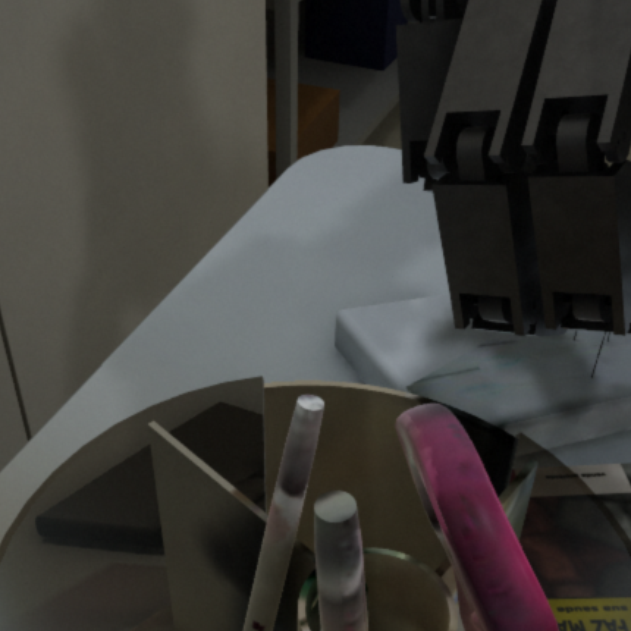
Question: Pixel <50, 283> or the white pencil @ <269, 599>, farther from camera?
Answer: pixel <50, 283>

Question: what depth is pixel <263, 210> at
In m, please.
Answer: 0.569 m

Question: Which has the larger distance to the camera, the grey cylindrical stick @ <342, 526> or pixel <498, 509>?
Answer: the grey cylindrical stick @ <342, 526>

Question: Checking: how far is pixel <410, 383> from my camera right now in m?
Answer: 0.410 m

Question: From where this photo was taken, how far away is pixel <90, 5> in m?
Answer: 0.926 m

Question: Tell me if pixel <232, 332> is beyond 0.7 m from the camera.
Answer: no

